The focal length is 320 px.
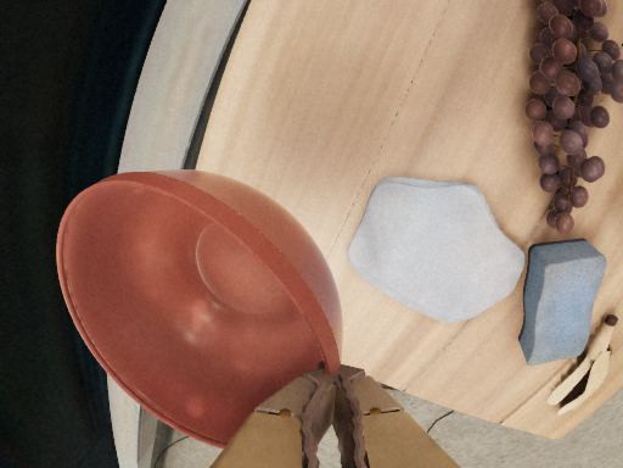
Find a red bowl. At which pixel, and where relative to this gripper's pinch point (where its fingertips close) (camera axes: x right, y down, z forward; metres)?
[183, 276], offset (-0.086, -0.024, 0.076)

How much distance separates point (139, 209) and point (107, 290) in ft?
0.176

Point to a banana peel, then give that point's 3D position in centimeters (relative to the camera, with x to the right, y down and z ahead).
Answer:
(601, 358), at (31.4, 13.5, 23.1)

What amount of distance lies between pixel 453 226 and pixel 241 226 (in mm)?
205

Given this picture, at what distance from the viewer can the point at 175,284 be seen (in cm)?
18.7

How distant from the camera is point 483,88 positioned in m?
0.203

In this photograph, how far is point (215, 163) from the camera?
11.08 inches

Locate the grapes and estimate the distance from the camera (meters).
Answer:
[576, 139], 0.158 meters

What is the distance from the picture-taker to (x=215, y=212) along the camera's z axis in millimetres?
86

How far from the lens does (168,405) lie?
0.155 m

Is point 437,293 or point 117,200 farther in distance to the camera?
point 437,293

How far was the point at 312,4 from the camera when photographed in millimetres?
209

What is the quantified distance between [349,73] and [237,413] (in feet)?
0.793

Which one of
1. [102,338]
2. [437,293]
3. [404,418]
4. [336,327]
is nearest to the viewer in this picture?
[404,418]

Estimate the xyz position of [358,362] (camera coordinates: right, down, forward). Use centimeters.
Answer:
(5.1, 14.0, 33.1)

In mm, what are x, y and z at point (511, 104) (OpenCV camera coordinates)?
(154, -99, 201)

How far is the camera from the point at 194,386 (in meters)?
0.169

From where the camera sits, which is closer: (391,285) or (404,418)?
(404,418)

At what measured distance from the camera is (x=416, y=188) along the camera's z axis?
0.790 feet

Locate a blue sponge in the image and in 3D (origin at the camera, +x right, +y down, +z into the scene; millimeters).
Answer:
(554, 305), at (202, 59, 212)

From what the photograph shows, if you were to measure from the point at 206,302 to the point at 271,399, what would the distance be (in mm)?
126
